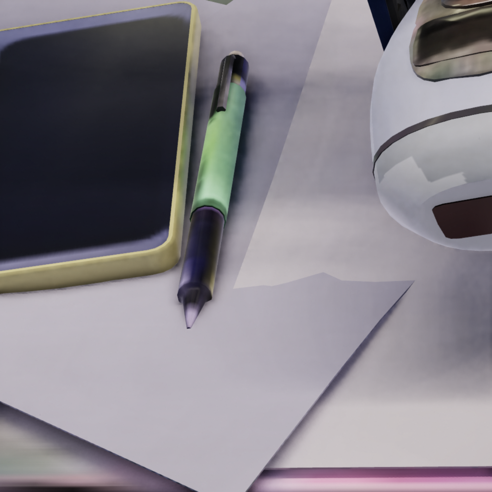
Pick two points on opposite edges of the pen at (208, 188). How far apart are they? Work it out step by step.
Actual size ~ 1.1 cm
Edges: (195, 186), (230, 193)
Apparent size = sqrt((230 - 195)**2 + (193 - 186)**2) = 36 px
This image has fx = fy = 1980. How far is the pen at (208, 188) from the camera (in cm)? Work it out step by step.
Depth = focal length * actual size / apparent size = 1980 * 1.1 / 36 = 60.5 cm
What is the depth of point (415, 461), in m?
0.49
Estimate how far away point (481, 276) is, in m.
0.55
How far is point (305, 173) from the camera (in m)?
0.61
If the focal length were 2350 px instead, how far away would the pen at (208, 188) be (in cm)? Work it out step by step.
Depth = focal length * actual size / apparent size = 2350 * 1.1 / 36 = 71.8 cm
